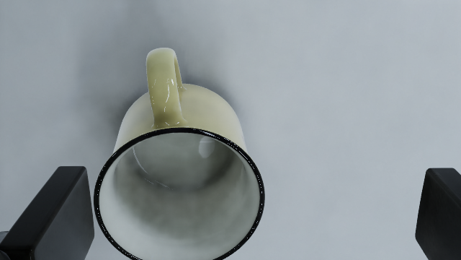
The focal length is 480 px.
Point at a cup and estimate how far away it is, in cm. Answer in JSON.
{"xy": [214, 190], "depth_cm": 34.5}
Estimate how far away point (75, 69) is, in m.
0.321
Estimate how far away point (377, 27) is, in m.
0.326
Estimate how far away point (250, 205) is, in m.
0.285
